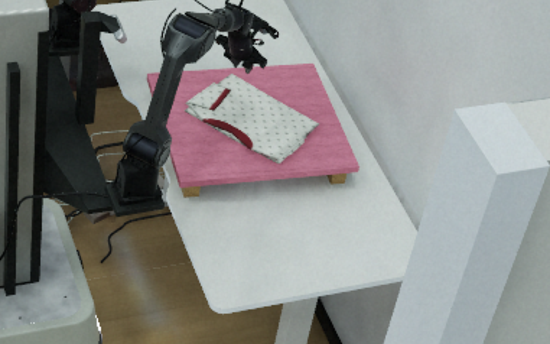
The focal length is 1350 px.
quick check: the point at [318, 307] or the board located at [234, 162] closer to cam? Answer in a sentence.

The board located at [234, 162] is closer to the camera.

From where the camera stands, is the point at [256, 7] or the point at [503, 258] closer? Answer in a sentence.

The point at [503, 258] sits closer.

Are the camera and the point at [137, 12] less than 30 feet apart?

yes

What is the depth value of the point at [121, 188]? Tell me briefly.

Roughly 10.2 feet from the viewpoint.

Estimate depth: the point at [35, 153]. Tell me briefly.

Approximately 10.8 feet.

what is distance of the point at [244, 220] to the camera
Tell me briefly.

About 11.2 feet from the camera.

